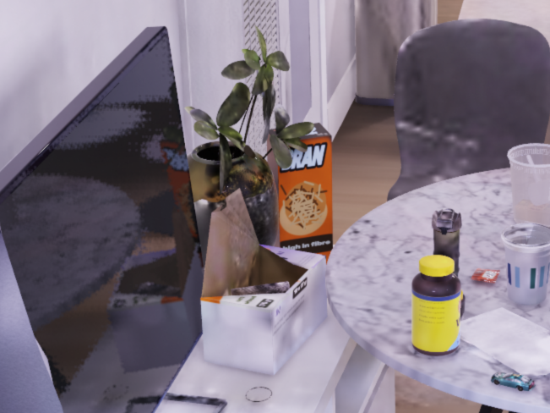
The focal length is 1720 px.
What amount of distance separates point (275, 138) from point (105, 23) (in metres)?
0.41

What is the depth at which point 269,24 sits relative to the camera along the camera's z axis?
4.19 m

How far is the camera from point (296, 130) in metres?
3.38

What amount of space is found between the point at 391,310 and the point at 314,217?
480 mm

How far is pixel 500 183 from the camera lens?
3.57 metres

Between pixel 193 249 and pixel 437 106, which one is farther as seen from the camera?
pixel 437 106

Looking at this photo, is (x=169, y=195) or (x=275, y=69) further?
(x=275, y=69)

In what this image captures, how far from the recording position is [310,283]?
10.597 ft

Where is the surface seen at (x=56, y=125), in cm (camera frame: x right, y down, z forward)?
(-33.1, -12.2, 259.9)

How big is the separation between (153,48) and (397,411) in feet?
5.04

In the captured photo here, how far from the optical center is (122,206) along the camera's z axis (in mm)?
2808

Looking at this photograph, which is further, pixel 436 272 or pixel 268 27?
pixel 268 27

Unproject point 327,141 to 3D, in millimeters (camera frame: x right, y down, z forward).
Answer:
(104, -129, 3429)

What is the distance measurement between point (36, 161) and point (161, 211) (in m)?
0.54

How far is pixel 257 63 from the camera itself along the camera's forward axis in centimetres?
328.5

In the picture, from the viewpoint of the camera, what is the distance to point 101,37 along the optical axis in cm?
339.8

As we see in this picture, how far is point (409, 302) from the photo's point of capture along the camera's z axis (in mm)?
3084
